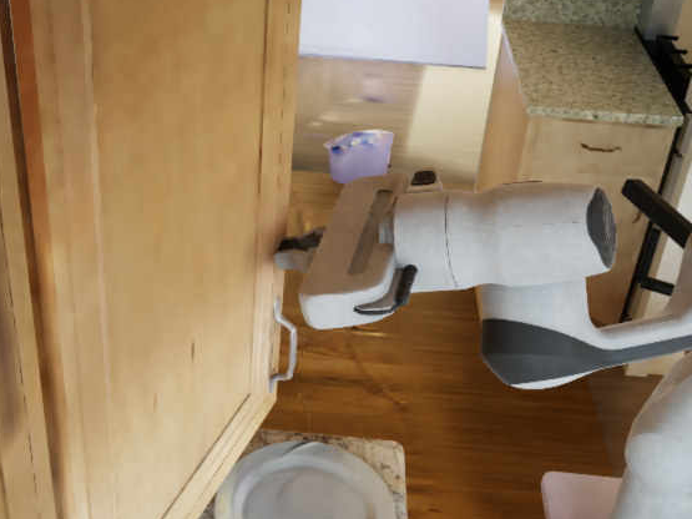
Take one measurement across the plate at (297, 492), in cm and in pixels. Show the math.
Real span ≈ 28.0 cm
Opposite edges: (214, 514), (394, 514)
Span in pixels = 394 − 214 = 180 px
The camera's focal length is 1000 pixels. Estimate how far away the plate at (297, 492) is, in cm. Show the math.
Distance from the camera = focal length × real span / span in pixels = 1000 × 28.0 / 180 = 155.6 cm
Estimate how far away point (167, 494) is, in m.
0.874
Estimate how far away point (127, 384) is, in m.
0.737
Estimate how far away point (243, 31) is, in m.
0.759
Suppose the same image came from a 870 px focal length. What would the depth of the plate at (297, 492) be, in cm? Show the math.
Distance from the camera = focal length × real span / span in pixels = 870 × 28.0 / 180 = 135.3 cm
